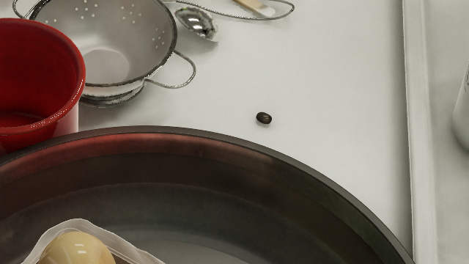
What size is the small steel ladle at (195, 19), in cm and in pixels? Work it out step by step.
True span ≈ 3.4 cm
Endpoints: (178, 8), (220, 35)
Span in pixels = √((220 - 178)² + (35 - 8)²) = 50 px
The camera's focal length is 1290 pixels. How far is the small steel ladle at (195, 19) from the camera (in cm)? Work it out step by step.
Depth = focal length × true span / span in pixels = 1290 × 3.4 / 50 = 87.7 cm
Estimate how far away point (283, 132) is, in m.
0.841
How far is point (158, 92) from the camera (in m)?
0.856
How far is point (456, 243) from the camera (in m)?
0.786
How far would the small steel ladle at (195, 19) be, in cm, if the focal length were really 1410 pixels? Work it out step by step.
Depth = focal length × true span / span in pixels = 1410 × 3.4 / 50 = 95.9 cm
